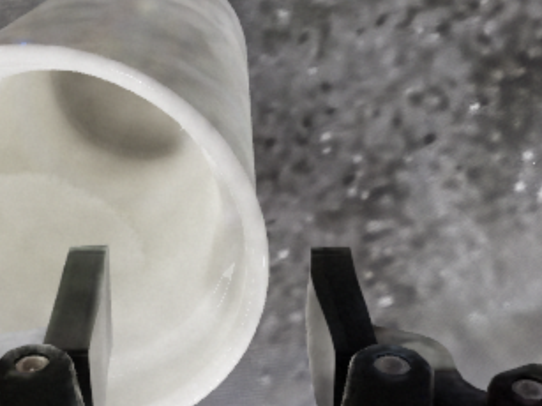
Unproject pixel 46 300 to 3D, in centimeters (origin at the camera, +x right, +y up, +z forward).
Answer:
(-5.6, -2.4, 25.3)

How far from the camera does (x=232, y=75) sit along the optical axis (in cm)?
25.8

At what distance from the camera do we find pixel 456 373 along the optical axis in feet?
0.514

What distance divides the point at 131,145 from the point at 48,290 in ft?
0.300

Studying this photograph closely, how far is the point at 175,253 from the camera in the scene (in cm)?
26.4

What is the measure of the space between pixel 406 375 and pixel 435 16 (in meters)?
0.208

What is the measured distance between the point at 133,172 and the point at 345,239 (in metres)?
0.084

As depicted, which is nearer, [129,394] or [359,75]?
[129,394]

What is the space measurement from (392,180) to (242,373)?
97 millimetres

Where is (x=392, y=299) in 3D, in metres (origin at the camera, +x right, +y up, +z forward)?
(0.044, -0.035, 0.376)

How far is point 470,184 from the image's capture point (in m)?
0.357

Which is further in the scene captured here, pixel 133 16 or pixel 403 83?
pixel 403 83

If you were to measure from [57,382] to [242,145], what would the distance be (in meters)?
0.095

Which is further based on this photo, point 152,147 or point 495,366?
point 495,366

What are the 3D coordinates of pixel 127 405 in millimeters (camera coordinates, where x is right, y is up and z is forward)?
(-32, -45, 227)

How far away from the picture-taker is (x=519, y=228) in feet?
1.191

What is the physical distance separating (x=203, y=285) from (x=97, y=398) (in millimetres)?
72

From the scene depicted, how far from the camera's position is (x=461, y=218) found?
1.188 ft

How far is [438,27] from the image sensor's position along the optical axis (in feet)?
1.098

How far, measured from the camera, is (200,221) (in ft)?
0.867

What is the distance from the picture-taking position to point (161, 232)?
0.925 ft

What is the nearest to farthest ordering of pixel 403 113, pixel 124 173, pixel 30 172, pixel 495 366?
pixel 30 172 → pixel 124 173 → pixel 403 113 → pixel 495 366

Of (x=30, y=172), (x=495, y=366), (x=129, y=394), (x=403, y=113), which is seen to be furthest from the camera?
(x=495, y=366)
